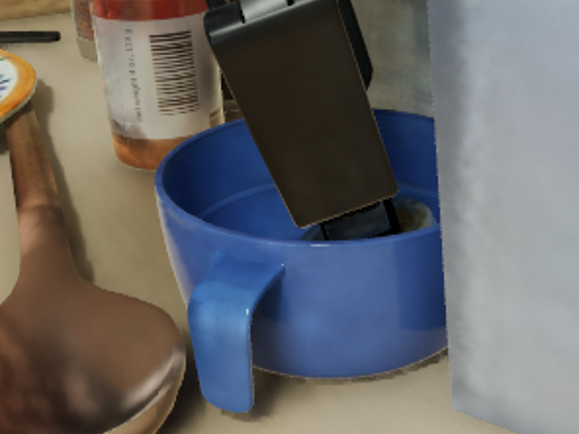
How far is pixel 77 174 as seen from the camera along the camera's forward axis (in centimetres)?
38.1

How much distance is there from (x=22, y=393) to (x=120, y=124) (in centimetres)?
17.2

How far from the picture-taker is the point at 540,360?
186 millimetres

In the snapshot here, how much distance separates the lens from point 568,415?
0.628 ft

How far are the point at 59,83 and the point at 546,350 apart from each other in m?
0.403

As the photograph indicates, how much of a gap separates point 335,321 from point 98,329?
0.252 feet

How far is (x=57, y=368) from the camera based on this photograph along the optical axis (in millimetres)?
237

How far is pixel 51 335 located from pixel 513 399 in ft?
0.448

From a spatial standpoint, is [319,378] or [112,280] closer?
[319,378]

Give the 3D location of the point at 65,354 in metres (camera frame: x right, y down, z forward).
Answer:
(-0.066, 0.041, 0.241)

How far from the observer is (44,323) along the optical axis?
0.249 m

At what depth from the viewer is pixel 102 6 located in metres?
0.350

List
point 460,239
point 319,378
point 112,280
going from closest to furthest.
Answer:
point 460,239 → point 319,378 → point 112,280

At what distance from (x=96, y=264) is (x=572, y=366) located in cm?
18.3

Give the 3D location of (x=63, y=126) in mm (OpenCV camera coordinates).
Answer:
(-119, -48, 442)

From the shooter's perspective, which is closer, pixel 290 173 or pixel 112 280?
pixel 290 173

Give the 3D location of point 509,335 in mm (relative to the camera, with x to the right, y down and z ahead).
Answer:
(52, 28, 187)

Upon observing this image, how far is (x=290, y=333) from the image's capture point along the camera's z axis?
0.219m

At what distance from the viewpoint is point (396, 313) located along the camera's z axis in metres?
0.216

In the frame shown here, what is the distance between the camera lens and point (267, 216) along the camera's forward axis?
306 millimetres

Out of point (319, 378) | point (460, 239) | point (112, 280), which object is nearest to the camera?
point (460, 239)

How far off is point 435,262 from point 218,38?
0.086 meters
